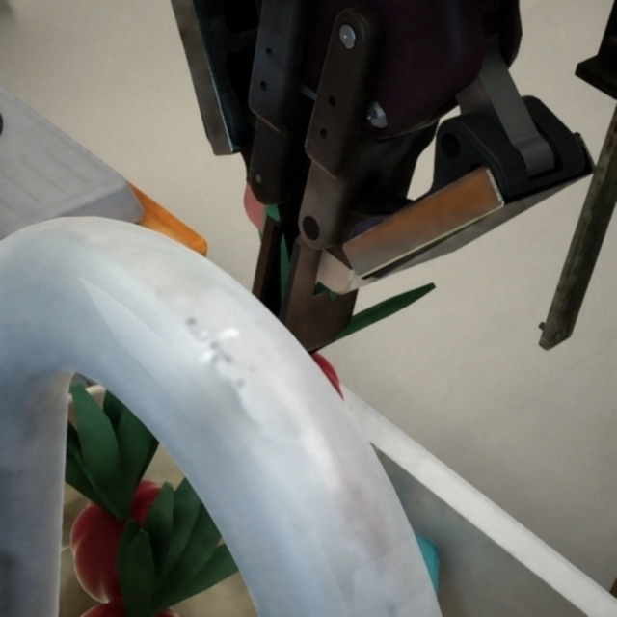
(1) the surface at (x=47, y=42) vs the surface at (x=184, y=595), which is further away
Solution: surface at (x=47, y=42)
(2) How far is the surface at (x=529, y=57) away from the surface at (x=184, y=595), in feet? Round it. Leave out the unit.
Solution: 5
(3) Is the camera more than 7 feet away from the surface at (x=171, y=152)? Reply YES or NO.
Solution: NO.
(4) I need to know: is the surface at (x=25, y=541) over 0.4 feet from the camera? Reply YES or NO.
Solution: YES.
(5) Is the surface at (x=529, y=57) more remote from the camera than the surface at (x=484, y=256)? Reply YES or NO.
Solution: YES.
